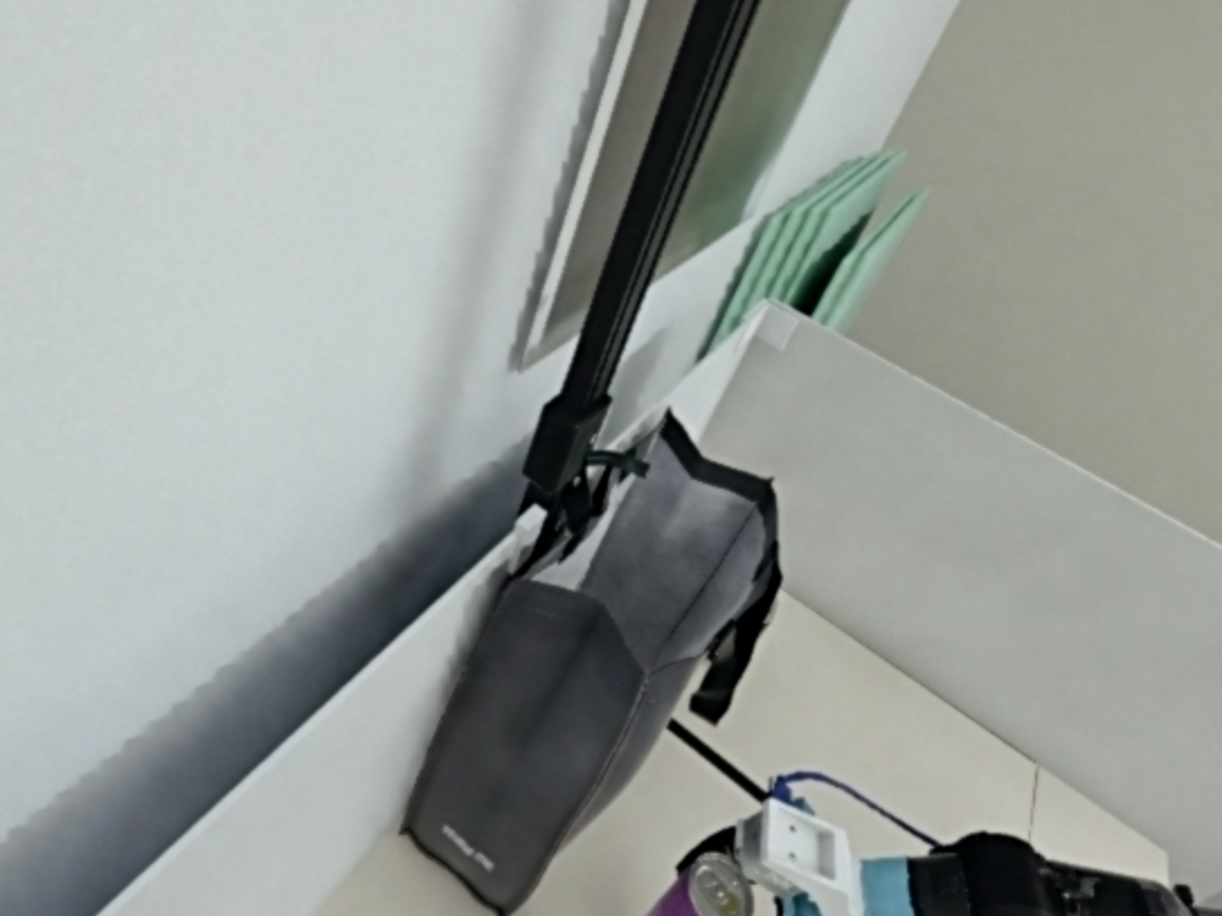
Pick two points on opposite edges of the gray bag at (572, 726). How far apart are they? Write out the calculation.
Real span ≈ 46.8 cm
Edge pixels: (474, 897), (723, 463)
Span in the image = √((723 − 474)² + (897 − 463)²) = 500 px
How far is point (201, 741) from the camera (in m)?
0.596
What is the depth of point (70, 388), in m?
0.329
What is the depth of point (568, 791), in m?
0.626
